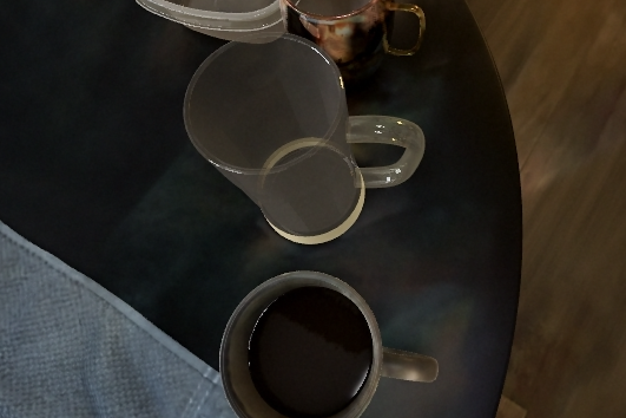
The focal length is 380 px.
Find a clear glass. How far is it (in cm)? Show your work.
Position in the image: (309, 163)
Endpoints: (238, 186), (343, 82)
Span in the image = √((343 - 238)² + (186 - 82)²) = 148 px
Actual span ≈ 7.9 cm
Depth = focal length · actual span / span in the image = 380 · 7.9 / 148 = 20.3 cm
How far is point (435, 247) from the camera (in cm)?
32.6
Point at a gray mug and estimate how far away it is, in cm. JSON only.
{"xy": [305, 358], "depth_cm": 23.3}
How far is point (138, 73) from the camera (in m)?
0.392
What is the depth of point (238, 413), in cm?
19.8
